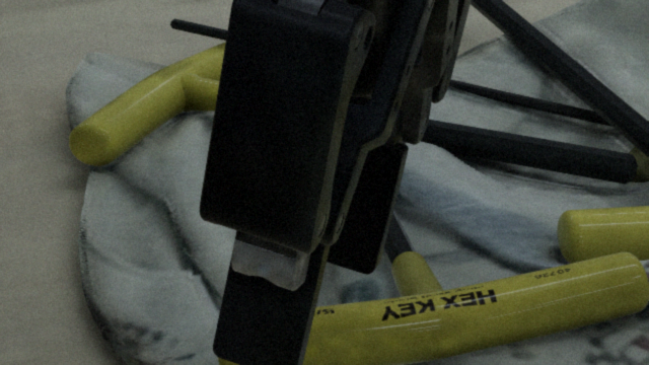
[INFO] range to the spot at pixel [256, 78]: 428 millimeters
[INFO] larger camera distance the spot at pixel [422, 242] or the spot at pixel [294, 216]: the spot at pixel [422, 242]
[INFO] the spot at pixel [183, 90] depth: 799 millimeters
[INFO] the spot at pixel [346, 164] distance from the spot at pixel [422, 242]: 197 millimeters
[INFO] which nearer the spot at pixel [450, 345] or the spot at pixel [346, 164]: the spot at pixel [346, 164]
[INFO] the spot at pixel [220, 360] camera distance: 577 millimeters
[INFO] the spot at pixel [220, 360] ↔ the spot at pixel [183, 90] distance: 240 millimeters
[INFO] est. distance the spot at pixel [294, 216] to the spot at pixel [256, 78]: 33 millimeters
